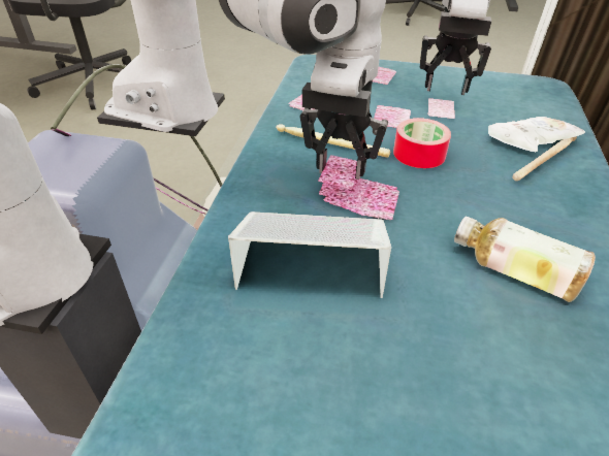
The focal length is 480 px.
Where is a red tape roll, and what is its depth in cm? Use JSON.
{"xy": [418, 149], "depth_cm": 86.6}
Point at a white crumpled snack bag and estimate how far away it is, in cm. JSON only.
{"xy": [518, 131], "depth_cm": 94.5}
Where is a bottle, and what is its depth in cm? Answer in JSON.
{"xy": [502, 243], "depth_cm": 66.3}
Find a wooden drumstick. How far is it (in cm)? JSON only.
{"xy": [517, 175], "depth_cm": 86.4}
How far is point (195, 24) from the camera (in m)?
0.88
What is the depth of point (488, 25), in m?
0.87
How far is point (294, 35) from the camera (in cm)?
55.7
